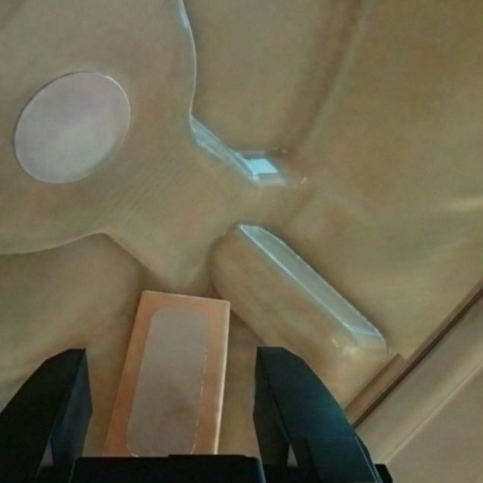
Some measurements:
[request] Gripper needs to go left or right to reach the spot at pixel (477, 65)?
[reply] right
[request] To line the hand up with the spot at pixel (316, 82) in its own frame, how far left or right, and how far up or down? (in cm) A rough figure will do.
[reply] 5 cm to the right and 8 cm up
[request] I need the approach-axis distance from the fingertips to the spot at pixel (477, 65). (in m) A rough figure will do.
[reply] 0.03 m
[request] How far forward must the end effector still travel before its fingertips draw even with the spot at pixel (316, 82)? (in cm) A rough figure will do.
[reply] 6 cm
